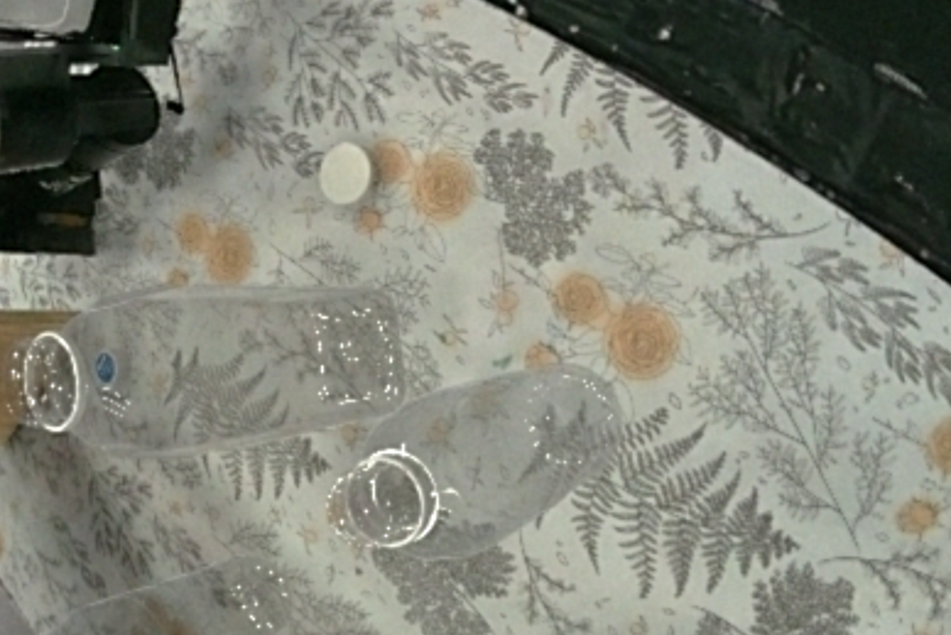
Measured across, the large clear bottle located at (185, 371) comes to 7.5 cm.
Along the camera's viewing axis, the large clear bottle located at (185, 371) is 31.1 cm out.
